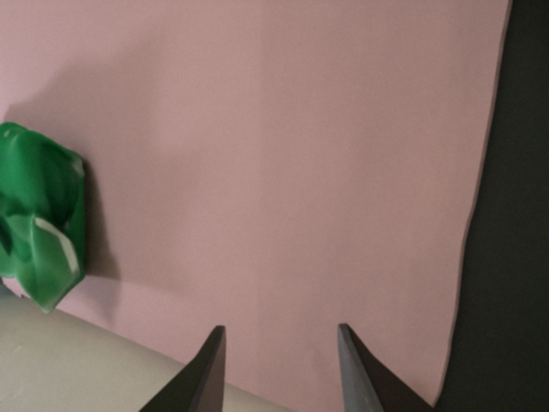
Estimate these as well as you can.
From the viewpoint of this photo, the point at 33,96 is 39.3 cm away.
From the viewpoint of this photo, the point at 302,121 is 25.9 cm away.
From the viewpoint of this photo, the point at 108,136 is 35.8 cm away.
